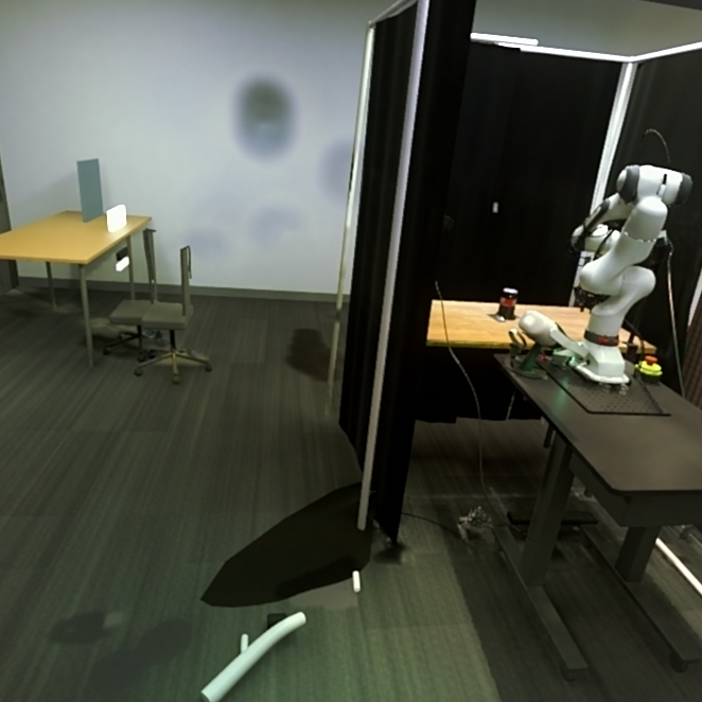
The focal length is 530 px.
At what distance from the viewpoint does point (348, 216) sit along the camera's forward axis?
284.7 centimetres

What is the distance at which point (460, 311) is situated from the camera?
2626 mm

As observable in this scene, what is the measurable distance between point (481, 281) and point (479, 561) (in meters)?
1.582

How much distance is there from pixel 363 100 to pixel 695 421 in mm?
2056

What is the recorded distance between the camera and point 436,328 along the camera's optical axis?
2340 millimetres

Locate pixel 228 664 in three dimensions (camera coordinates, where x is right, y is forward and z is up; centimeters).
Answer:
(-39.4, 169.6, -100.9)

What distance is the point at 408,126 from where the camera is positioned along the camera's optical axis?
1.683 m

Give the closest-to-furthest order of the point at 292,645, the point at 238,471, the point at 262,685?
1. the point at 262,685
2. the point at 292,645
3. the point at 238,471

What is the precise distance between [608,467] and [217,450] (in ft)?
6.607

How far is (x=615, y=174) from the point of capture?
108.29 inches

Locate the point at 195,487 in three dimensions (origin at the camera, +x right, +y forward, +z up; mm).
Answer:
(-738, 2524, -649)

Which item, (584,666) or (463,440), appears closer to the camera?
(584,666)

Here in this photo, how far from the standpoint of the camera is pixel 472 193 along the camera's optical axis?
2792mm

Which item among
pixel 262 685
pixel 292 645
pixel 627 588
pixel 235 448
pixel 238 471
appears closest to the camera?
pixel 262 685

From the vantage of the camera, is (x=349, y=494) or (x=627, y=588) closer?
(x=627, y=588)

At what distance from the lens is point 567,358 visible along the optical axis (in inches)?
78.31

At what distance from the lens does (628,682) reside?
1738 mm

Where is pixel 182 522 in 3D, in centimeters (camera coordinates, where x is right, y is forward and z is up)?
(-72.6, 229.3, -74.1)

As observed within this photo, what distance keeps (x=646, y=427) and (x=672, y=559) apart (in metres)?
1.041

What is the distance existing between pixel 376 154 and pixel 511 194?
0.883 meters

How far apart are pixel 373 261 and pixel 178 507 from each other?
144.6cm

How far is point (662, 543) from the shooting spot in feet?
7.741
